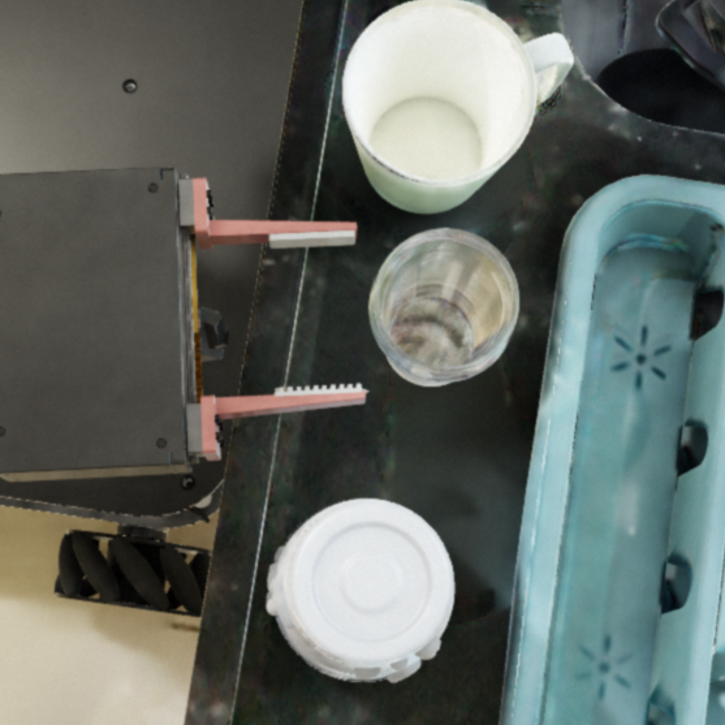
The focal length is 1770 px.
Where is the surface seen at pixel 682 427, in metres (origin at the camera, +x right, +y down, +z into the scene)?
(0.166, 0.034, 0.921)

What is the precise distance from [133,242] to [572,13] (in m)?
0.413

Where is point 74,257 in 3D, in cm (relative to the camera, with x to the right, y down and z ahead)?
(-13.3, -4.9, 81.9)

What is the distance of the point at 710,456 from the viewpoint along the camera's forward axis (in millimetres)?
876

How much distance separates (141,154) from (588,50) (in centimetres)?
54.5

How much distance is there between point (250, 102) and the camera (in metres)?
1.554

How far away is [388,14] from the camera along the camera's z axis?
84.3cm

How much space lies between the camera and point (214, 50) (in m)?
1.561

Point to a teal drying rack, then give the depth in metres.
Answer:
(655, 233), 0.924 metres

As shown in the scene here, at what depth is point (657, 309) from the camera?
36.71 inches

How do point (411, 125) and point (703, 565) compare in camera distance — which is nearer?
point (703, 565)

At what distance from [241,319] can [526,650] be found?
0.716 m

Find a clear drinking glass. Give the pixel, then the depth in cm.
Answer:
[414,319], 93.4 cm

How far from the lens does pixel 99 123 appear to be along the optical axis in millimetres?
1548

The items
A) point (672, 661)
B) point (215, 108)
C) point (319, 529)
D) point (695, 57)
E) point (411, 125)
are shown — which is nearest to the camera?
point (319, 529)

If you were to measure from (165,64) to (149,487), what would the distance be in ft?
1.220

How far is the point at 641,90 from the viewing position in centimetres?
110.8

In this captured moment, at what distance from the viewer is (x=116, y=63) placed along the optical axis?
1.557 m

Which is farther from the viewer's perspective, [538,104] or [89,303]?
[538,104]
